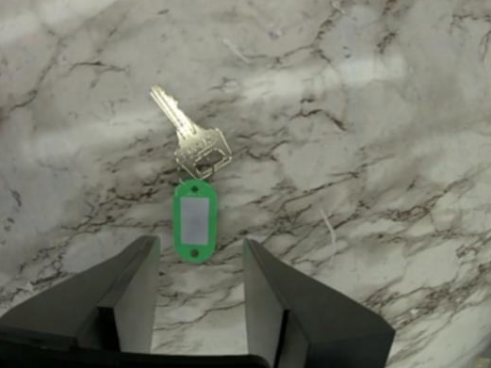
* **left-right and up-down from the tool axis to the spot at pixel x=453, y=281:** 8in to the right; 2in down
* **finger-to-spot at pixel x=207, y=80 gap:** 3in
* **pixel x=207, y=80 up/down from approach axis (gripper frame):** 3in up
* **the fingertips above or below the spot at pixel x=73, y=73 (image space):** below
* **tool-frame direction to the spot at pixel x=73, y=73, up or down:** up
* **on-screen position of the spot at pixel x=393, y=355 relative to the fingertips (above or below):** below
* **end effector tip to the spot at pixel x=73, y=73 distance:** 4in
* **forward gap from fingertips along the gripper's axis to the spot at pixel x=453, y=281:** 2in
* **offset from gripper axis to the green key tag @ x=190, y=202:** 0in to the left; 1in up
